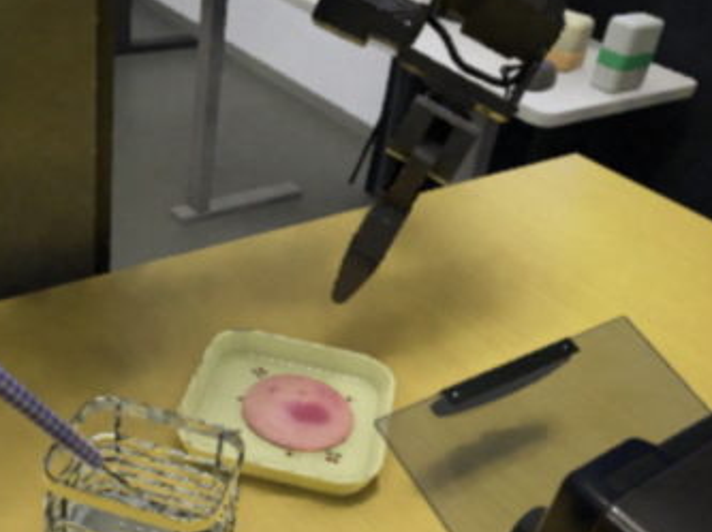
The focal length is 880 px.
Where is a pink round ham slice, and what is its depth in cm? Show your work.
Pixel: (321, 421)
Opposite edges: (242, 404), (354, 423)
Size in pixels = √((354 - 242)² + (423 - 404)²) = 114 px
True size ≈ 8.9 cm
Distance = focal length · true size / size in pixels = 880 · 8.9 / 114 = 68.7 cm
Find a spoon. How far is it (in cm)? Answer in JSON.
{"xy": [41, 421], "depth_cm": 46.6}
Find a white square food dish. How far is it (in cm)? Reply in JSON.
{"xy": [244, 364], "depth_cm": 72.7}
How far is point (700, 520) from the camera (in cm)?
35.7
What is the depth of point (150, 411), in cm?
51.9
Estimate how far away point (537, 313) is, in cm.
86.0
